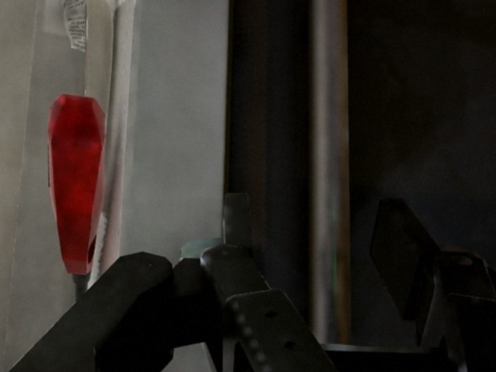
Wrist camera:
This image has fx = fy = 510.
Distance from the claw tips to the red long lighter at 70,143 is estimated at 4 in.
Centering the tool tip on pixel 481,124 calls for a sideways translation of 4 in to the right.
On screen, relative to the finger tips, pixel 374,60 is higher.
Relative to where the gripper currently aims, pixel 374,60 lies 2 in to the right and 1 in up.
